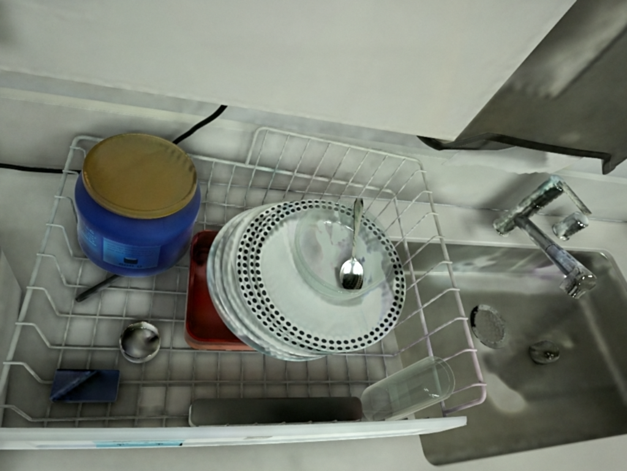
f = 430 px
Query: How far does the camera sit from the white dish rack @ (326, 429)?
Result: 51.1 cm
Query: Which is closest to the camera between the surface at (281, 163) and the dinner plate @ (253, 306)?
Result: the dinner plate @ (253, 306)
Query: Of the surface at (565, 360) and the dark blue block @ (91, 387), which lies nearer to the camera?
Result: the dark blue block @ (91, 387)
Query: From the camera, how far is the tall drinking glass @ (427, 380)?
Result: 53.6 cm
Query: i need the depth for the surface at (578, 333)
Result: 112.2 cm
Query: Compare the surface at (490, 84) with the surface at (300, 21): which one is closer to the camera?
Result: the surface at (300, 21)
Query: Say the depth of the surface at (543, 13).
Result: 23.5 cm
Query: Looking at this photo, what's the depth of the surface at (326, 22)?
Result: 22.1 cm
